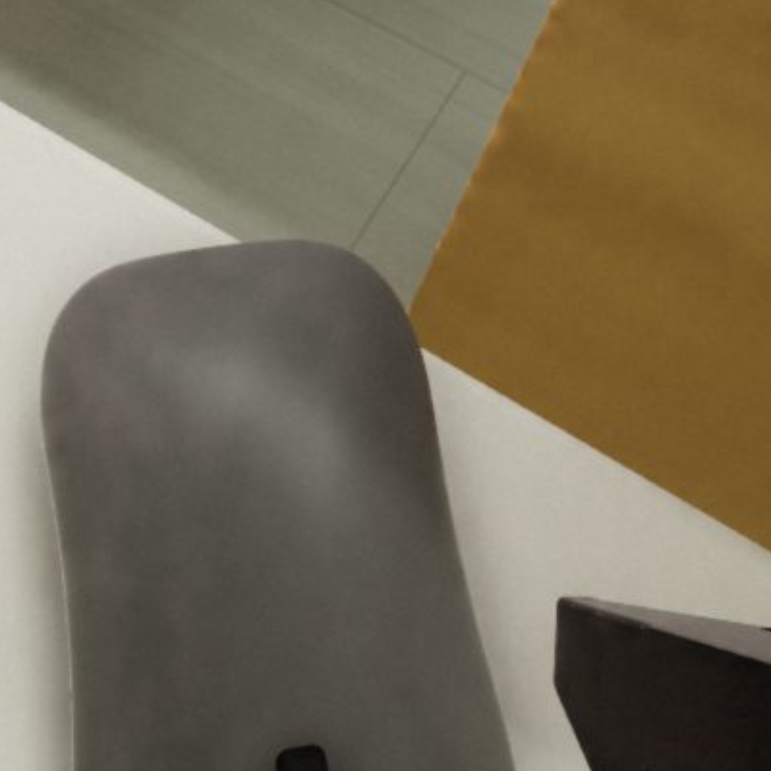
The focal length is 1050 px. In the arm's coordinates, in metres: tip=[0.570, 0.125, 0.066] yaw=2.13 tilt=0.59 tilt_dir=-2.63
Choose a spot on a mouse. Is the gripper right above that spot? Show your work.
Mouse: at (257, 688)
Where the gripper would land: (241, 639)
Offset right in the image ~ 0.002 m
Offset up in the image ~ -0.006 m
Image right, in the arm's axes = (cos(yaw), sin(yaw)) = (cos(2.13), sin(2.13)) = (-0.531, 0.848)
Image up, in the arm's axes = (-sin(yaw), cos(yaw)) = (-0.848, -0.531)
Move = offset right * image right + offset up * image up = 0.002 * (-0.531, 0.848) + (-0.006) * (-0.848, -0.531) = (0.004, 0.005) m
New position = tip + move = (0.570, 0.125) + (0.004, 0.005) = (0.574, 0.130) m
Length of the move = sqrt(0.004**2 + 0.005**2) = 0.006 m
Lined up (within 0.02 m)? 0.006 < 0.02, so yes
